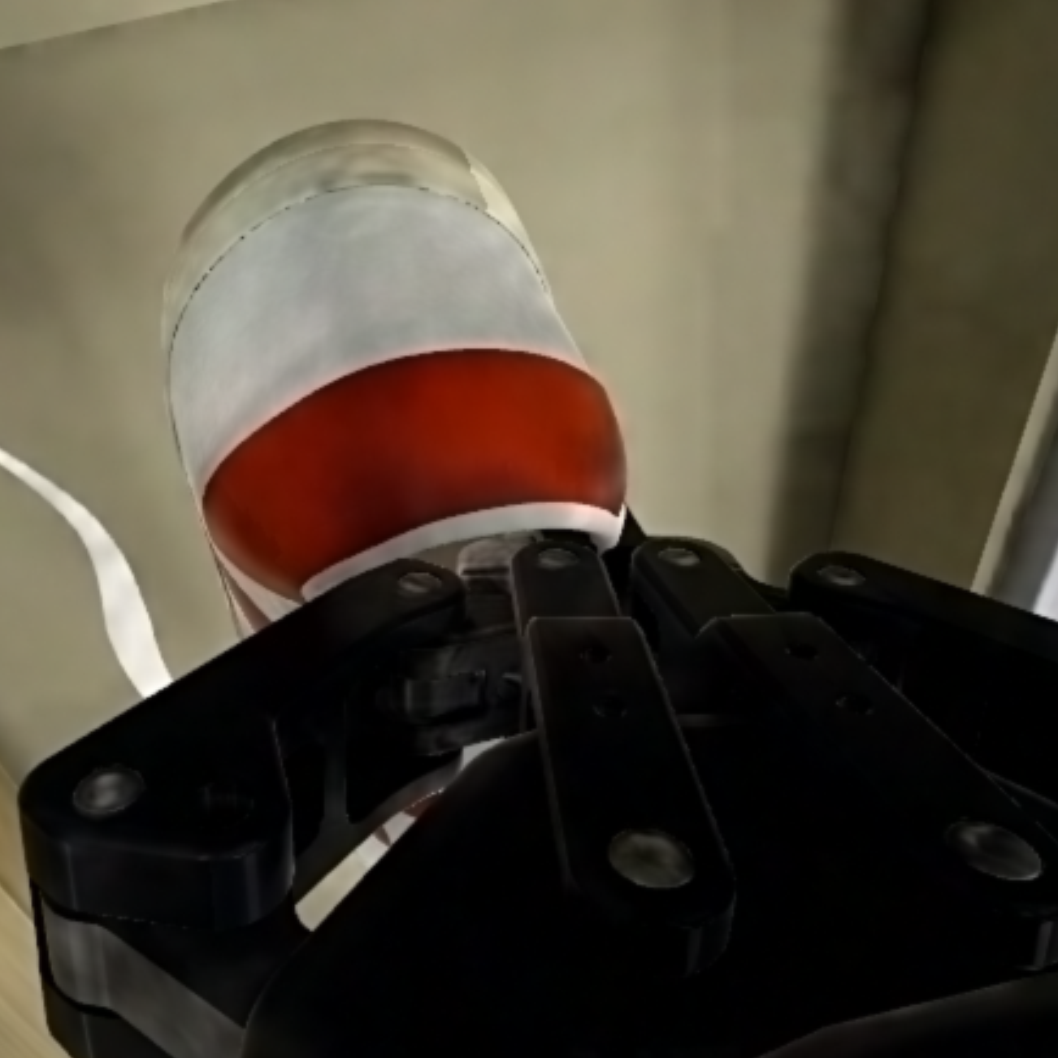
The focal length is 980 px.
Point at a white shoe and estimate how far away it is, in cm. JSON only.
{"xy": [393, 415], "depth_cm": 10.8}
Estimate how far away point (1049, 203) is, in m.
0.31
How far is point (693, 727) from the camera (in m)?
0.10
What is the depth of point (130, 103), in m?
0.32
